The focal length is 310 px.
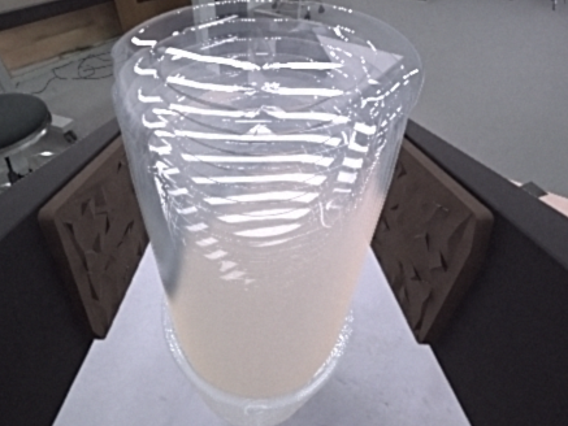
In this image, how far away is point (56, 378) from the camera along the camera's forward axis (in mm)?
38

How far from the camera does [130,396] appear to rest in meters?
0.199

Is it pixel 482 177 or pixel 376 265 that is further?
pixel 376 265

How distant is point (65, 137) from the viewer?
1272mm

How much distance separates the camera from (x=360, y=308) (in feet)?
0.843

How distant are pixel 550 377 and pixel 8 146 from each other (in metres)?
1.074

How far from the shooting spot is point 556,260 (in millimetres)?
31

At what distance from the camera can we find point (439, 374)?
0.766 ft

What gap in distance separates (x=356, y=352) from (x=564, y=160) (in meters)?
1.769

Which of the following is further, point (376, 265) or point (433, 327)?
point (376, 265)

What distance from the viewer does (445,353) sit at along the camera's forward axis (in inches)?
1.92

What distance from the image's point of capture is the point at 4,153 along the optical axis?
737 millimetres

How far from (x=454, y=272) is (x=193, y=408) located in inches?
8.33

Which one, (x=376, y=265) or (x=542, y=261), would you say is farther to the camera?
(x=376, y=265)

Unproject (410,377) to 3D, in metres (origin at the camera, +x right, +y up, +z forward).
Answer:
(0.081, -0.107, 0.230)

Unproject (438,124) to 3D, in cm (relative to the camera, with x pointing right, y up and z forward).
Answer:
(76.7, 47.9, 164.3)
